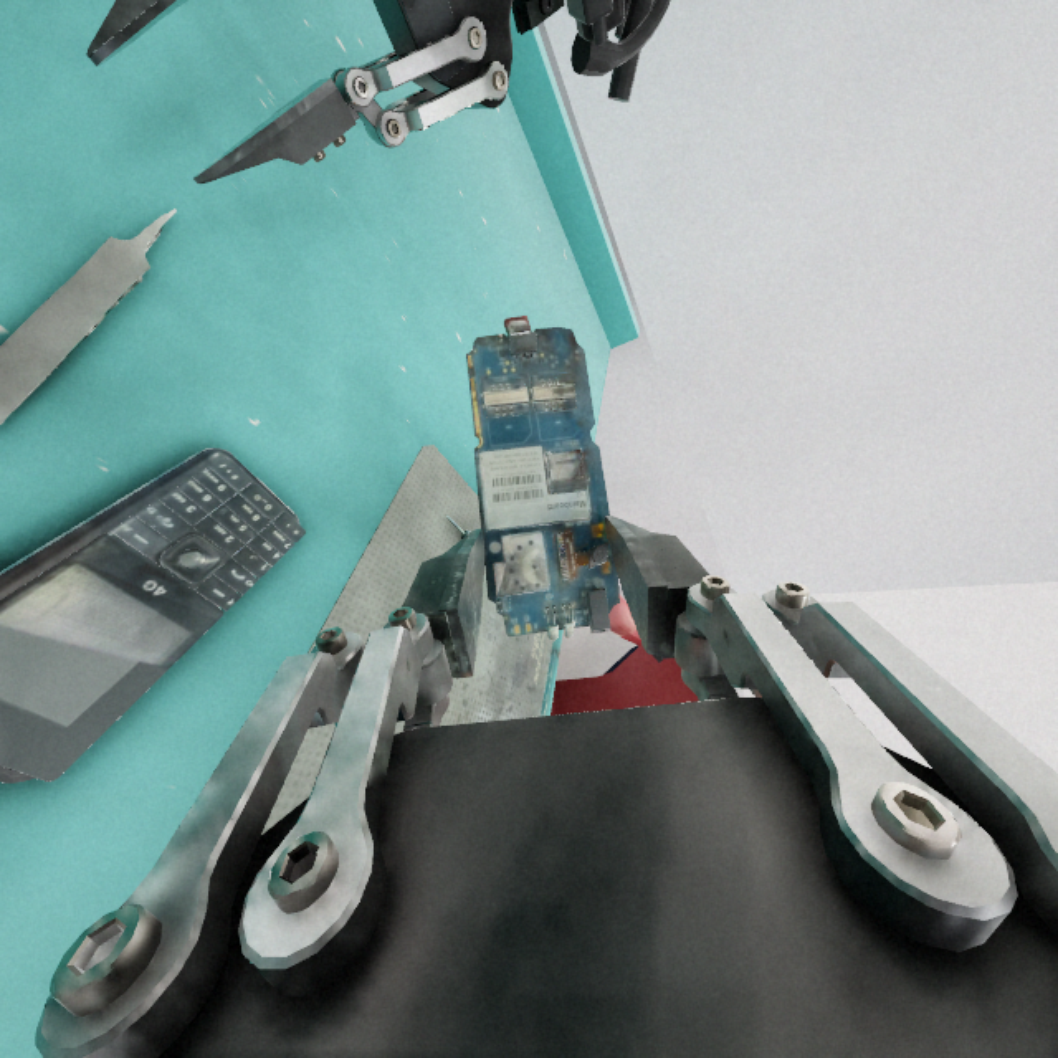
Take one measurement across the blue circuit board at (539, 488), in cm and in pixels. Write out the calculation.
Actual span ≈ 12.2 cm
Endpoints: (517, 315), (558, 630)
Span in pixels = sqrt((558 - 517)^2 + (630 - 315)^2) = 318 px
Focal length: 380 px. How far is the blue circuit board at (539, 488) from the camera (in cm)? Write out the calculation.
Depth = focal length * actual span / span in pixels = 380 * 12.2 / 318 = 14.6 cm
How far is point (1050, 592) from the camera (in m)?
1.170
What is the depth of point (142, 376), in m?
0.167
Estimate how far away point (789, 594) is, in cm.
6.9
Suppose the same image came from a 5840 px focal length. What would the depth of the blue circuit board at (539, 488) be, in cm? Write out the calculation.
Depth = focal length * actual span / span in pixels = 5840 * 12.2 / 318 = 224.1 cm
